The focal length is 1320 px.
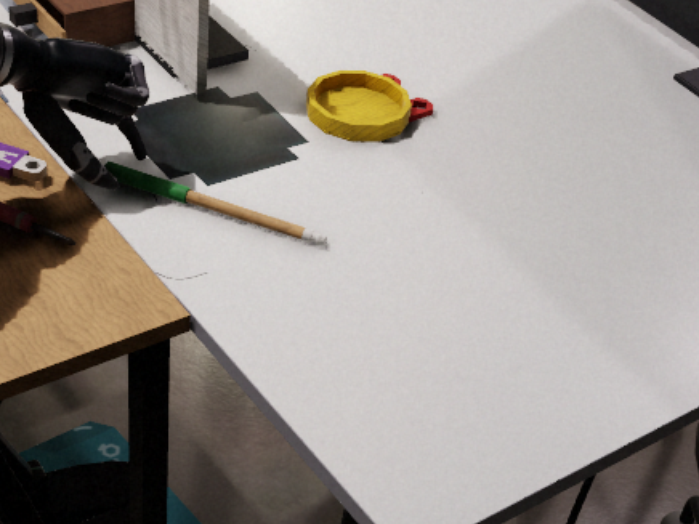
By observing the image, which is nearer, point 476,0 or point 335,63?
point 335,63

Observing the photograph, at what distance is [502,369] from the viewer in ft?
3.543

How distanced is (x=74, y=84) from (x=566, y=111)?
537 millimetres

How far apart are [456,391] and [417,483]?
0.106m

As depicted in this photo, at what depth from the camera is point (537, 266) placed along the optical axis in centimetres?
119.2

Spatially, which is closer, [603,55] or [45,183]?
[45,183]

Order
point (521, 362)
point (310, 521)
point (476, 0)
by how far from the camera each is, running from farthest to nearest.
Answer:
point (310, 521)
point (476, 0)
point (521, 362)

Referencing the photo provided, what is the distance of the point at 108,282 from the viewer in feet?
3.658

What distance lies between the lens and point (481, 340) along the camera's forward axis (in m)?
1.105

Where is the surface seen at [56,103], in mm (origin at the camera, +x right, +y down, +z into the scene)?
(-254, -138, 1159)

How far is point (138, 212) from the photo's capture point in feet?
3.922

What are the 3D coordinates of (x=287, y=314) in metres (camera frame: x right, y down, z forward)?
(-0.052, 0.044, 1.106)

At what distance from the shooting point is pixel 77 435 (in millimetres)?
1943

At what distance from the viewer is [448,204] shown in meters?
1.253

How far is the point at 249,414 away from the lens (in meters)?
2.065

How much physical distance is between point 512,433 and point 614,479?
1.066 m

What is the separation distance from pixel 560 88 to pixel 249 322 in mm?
527
